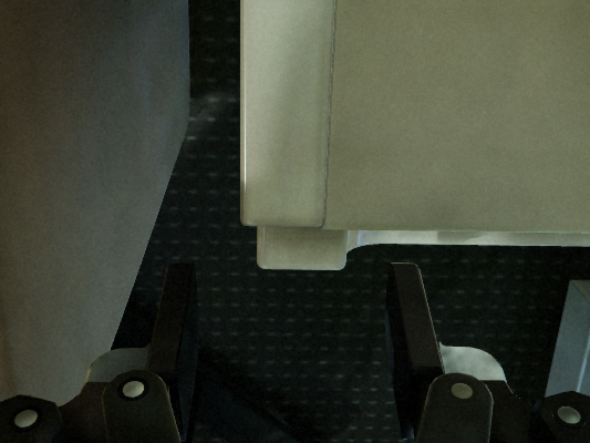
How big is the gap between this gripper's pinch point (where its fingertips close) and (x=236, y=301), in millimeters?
830

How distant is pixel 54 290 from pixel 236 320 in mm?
749

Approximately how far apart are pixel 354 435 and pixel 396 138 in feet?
3.349

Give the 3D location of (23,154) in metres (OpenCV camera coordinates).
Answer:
(-0.092, -0.023, 0.232)

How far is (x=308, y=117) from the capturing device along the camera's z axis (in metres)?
0.144

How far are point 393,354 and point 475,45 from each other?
0.233 ft

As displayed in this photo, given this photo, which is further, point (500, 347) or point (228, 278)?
point (500, 347)

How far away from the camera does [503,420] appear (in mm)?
129

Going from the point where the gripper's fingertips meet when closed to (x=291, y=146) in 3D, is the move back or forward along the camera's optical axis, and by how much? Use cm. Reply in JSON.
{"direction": "back", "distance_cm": 2.9}

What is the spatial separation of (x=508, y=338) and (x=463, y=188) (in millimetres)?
942

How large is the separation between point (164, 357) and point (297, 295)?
0.860m

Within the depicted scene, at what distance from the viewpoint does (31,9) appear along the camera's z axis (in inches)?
9.37

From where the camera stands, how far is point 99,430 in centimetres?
12.6

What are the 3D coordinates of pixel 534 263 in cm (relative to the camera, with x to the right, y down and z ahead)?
(33.9, 5.9, 98.6)

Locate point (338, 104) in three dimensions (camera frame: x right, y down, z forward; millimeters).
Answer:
(9, -25, 146)

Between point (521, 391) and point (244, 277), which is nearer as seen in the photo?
point (244, 277)

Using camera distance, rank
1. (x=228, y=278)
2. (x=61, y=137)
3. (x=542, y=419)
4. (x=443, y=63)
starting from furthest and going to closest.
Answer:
1. (x=228, y=278)
2. (x=61, y=137)
3. (x=443, y=63)
4. (x=542, y=419)

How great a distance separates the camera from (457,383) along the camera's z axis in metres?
0.130

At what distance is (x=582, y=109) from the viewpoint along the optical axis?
0.489ft

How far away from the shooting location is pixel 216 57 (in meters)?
0.852

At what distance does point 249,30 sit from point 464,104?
4.8cm

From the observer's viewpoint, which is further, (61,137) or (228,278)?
(228,278)

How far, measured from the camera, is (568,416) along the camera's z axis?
0.402 ft

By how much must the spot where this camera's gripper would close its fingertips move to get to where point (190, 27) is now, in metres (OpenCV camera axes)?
(-0.126, -0.254, 0.661)

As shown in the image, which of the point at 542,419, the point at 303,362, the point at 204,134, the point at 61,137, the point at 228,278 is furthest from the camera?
the point at 303,362

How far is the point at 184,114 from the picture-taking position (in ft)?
2.445

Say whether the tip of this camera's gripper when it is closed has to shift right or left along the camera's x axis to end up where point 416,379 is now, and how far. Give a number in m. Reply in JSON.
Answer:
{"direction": "right", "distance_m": 0.025}
